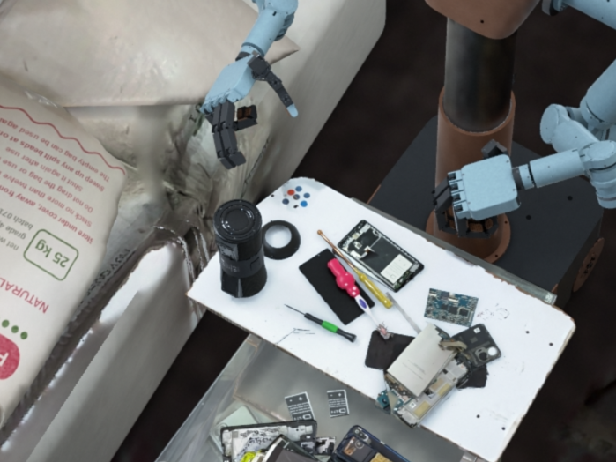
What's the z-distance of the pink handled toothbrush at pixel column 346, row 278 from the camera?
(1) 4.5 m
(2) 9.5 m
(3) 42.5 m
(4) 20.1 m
(1)
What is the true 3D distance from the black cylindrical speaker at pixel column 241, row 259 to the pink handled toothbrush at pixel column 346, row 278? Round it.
0.2 m
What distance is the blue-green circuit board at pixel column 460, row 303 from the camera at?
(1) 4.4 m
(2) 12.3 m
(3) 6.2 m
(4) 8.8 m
(1)
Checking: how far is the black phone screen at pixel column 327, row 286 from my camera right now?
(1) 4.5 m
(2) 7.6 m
(1)
